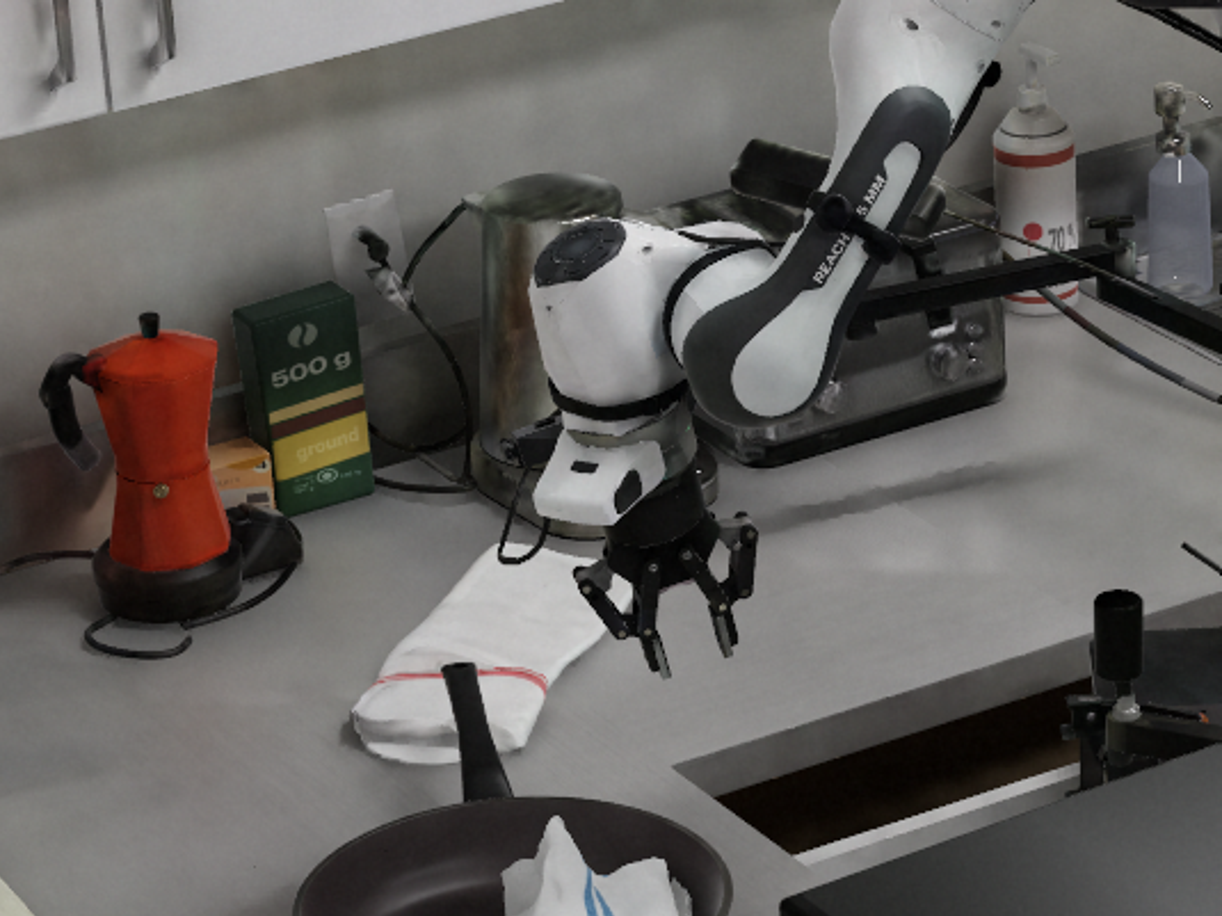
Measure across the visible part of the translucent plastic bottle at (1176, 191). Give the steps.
Physical size ≈ 5.3 cm
Edges: (1148, 191), (1207, 191)
Apparent size = 1207 - 1148 = 59 px
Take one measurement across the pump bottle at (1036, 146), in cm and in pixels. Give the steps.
Physical size ≈ 7.3 cm
Edges: (993, 148), (1075, 146)
Apparent size = √((1075 - 993)² + (148 - 146)²) = 82 px
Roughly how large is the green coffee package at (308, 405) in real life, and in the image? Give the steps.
Physical size ≈ 18.9 cm
Edges: (290, 292), (324, 506)
Apparent size = √((324 - 290)² + (506 - 292)²) = 217 px
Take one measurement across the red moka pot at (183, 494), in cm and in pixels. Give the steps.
Physical size ≈ 19.3 cm
Edges: (125, 335), (142, 570)
Apparent size = √((142 - 125)² + (570 - 335)²) = 236 px
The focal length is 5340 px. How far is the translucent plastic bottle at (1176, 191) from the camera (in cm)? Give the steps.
Depth = focal length · physical size / apparent size = 5340 · 5.3 / 59 = 479.7 cm
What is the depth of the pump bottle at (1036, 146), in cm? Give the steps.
Depth = focal length · physical size / apparent size = 5340 · 7.3 / 82 = 475.4 cm
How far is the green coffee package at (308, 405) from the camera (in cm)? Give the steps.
Depth = focal length · physical size / apparent size = 5340 · 18.9 / 217 = 465.1 cm
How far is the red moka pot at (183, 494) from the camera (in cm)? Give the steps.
Depth = focal length · physical size / apparent size = 5340 · 19.3 / 236 = 436.7 cm
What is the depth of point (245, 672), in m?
4.286
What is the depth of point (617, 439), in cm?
369.3
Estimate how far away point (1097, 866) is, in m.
2.138
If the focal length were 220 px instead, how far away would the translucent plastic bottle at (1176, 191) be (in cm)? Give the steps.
Depth = focal length · physical size / apparent size = 220 · 5.3 / 59 = 19.8 cm
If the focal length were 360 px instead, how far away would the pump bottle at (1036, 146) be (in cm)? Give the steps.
Depth = focal length · physical size / apparent size = 360 · 7.3 / 82 = 32.0 cm
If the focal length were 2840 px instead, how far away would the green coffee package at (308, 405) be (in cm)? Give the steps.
Depth = focal length · physical size / apparent size = 2840 · 18.9 / 217 = 247.4 cm
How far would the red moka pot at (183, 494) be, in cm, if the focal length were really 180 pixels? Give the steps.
Depth = focal length · physical size / apparent size = 180 · 19.3 / 236 = 14.7 cm
